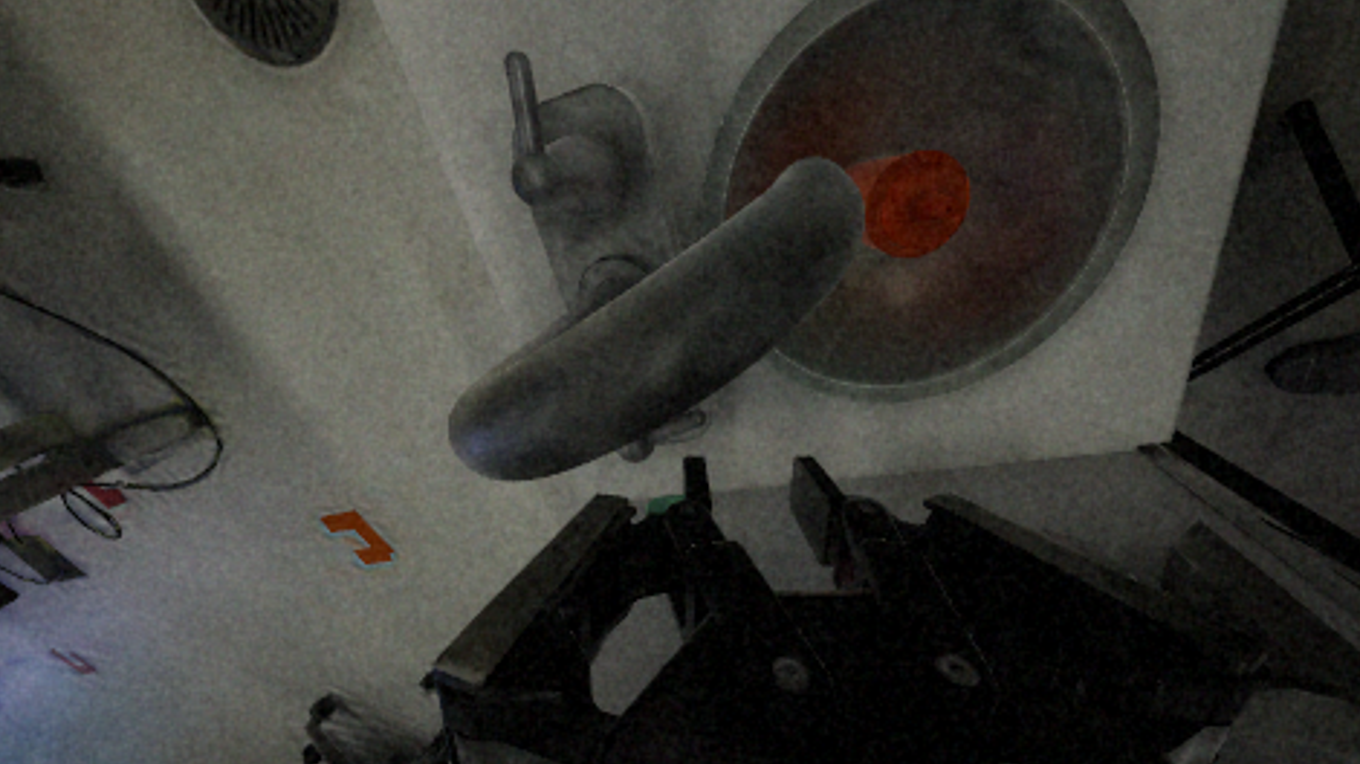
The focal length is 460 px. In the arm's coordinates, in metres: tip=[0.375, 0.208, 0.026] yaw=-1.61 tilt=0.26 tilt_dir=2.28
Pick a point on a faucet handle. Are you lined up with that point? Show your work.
Faucet handle: pixel (545, 183)
Spot straight below the gripper: (752, 390)
Gap right in the image ≈ -0.072 m
Gap up in the image ≈ 0.094 m
Image right, in the arm's axes = (cos(yaw), sin(yaw)) = (cos(-1.61), sin(-1.61)) = (-0.039, -0.999)
Image up, in the arm's axes = (-sin(yaw), cos(yaw)) = (0.999, -0.039)
Move = gap right · image right + gap up · image up = -0.072 · (-0.039, -0.999) + 0.094 · (0.999, -0.039) = (0.097, 0.068) m
Goal = tip + move = (0.375, 0.208) + (0.097, 0.068) = (0.472, 0.276) m
Length of the move = √(0.097² + 0.068²) = 0.118 m
Lined up (within 0.02 m)? 0.118 ≥ 0.02, so no
